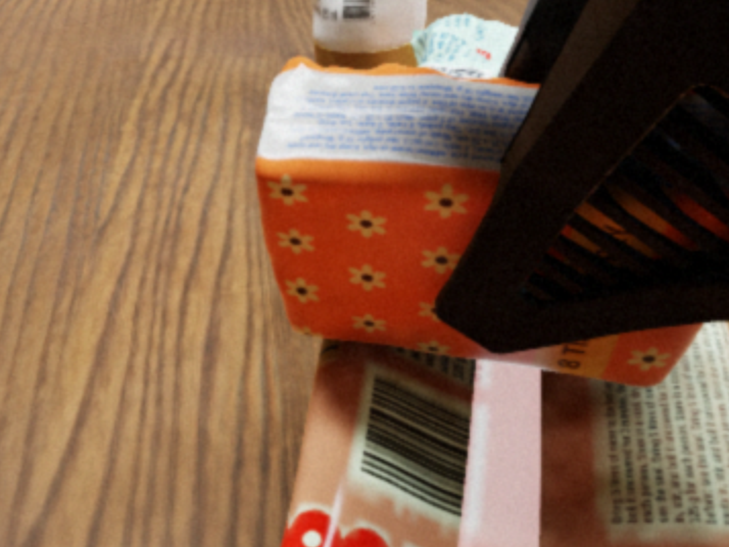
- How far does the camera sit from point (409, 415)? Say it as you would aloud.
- one hundred fifty-five millimetres
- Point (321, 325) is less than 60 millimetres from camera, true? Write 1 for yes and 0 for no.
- 0
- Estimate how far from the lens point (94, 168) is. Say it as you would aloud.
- three hundred twenty-two millimetres
